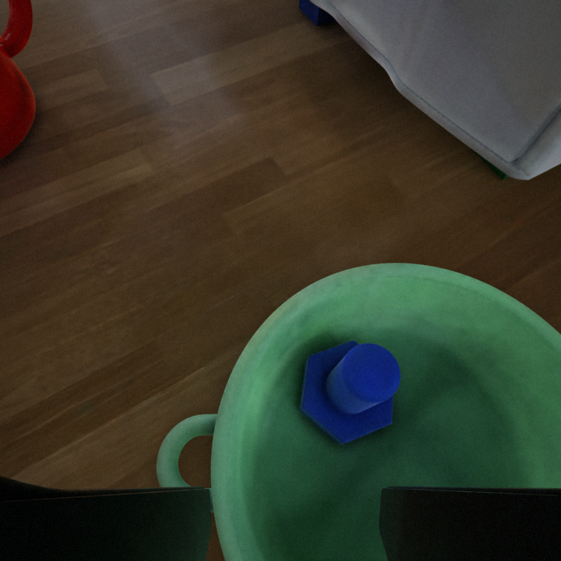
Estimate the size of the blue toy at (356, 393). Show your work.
Actual span ≈ 4.4 cm
Opposite edges: (302, 386), (393, 399)
Span in pixels = sqrt((393 - 302)^2 + (399 - 386)^2) = 92 px
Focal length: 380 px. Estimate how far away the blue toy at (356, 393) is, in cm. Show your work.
Depth = focal length * actual span / span in pixels = 380 * 4.4 / 92 = 18.2 cm
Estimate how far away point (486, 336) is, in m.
0.18
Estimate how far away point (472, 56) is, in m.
0.18
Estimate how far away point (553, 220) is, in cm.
25.1
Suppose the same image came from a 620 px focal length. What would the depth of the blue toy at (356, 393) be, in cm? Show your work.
Depth = focal length * actual span / span in pixels = 620 * 4.4 / 92 = 29.7 cm
